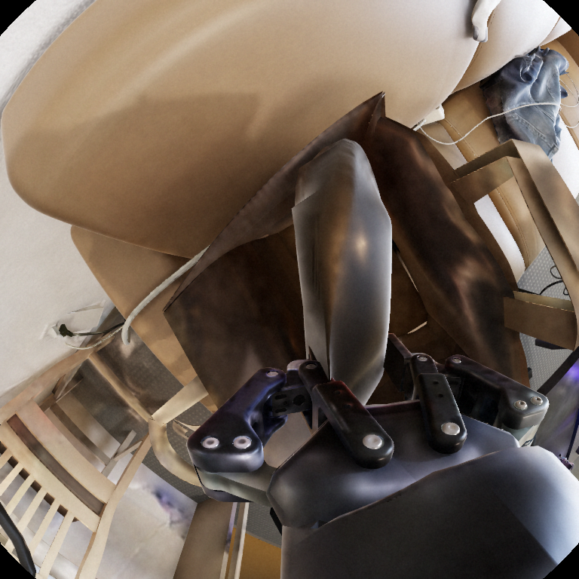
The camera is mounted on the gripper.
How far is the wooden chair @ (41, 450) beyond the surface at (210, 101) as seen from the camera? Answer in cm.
29.8 cm
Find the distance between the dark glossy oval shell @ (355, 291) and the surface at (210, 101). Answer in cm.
15.1 cm
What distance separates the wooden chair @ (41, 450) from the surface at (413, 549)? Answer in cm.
97.8 cm
